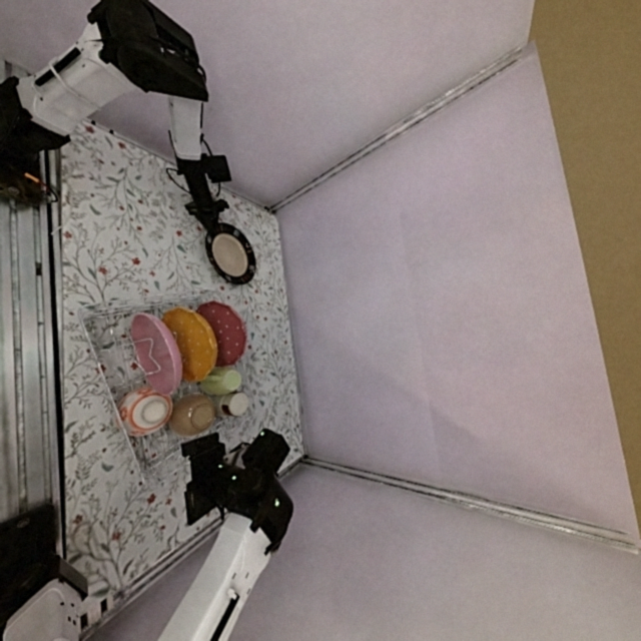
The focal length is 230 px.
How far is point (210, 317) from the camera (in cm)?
67.8
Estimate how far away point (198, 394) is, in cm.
64.6
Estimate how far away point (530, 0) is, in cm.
51.6
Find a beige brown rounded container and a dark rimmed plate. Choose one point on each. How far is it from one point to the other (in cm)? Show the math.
Beige brown rounded container: pixel (198, 408), depth: about 60.0 cm
Dark rimmed plate: pixel (236, 266), depth: about 86.9 cm
Difference in the image plane: about 43.2 cm
Depth difference = 86.9 - 60.0 = 26.9 cm
Total distance = sqrt(difference in the image plane^2 + depth difference^2) = sqrt(43.2^2 + 26.9^2) = 50.9 cm
